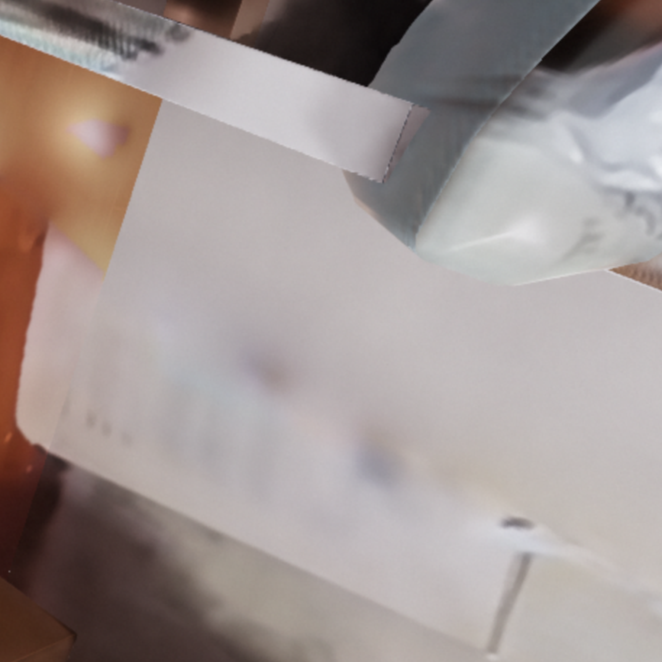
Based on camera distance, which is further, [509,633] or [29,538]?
[29,538]

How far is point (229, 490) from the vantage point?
1.123 meters

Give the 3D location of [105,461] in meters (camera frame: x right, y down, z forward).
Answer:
(-0.333, 0.192, 1.208)

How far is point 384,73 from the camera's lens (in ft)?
1.951

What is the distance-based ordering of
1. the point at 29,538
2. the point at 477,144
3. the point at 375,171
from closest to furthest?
the point at 477,144, the point at 375,171, the point at 29,538

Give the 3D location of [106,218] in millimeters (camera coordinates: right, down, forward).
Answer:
(-315, -158, 1143)

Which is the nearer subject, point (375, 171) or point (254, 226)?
point (375, 171)

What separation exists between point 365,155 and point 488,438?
596mm

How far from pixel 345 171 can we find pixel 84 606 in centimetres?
94.6

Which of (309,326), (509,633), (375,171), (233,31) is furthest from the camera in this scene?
(309,326)

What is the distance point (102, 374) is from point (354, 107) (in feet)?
2.801

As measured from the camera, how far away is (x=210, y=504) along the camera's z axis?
113.6 cm

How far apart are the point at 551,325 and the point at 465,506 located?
0.790 ft

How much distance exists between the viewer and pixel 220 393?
3.681 ft

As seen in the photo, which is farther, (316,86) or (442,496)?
(442,496)

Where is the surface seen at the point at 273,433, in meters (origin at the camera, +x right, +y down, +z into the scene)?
(-0.077, 0.137, 1.091)

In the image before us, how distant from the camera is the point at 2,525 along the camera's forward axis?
122.9cm

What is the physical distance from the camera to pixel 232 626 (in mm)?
1130

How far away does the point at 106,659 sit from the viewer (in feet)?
4.010

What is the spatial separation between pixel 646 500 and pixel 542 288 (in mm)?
259

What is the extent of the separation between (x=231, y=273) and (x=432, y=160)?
0.736m

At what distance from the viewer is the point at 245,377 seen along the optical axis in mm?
1105

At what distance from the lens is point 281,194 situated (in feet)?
3.514
